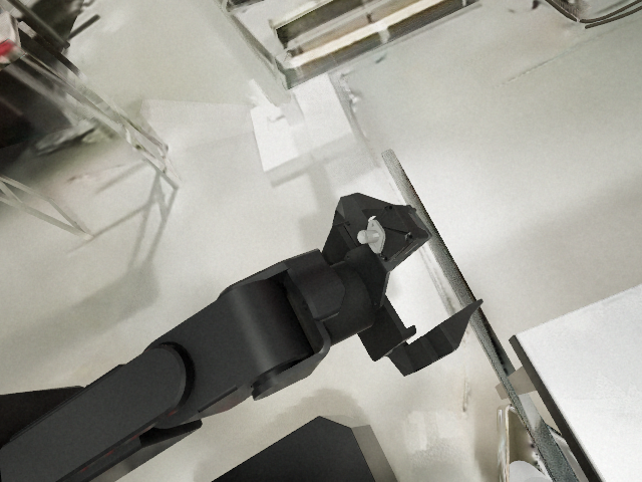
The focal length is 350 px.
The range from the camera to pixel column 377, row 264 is 9 inches.
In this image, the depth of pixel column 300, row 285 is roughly 10 inches.
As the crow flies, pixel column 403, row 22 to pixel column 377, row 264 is 73 inches.
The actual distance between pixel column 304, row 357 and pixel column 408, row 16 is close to 76 inches.
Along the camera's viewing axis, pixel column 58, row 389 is 12 inches out.
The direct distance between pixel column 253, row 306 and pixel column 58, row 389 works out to 8 inches.
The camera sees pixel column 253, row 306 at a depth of 9 inches.
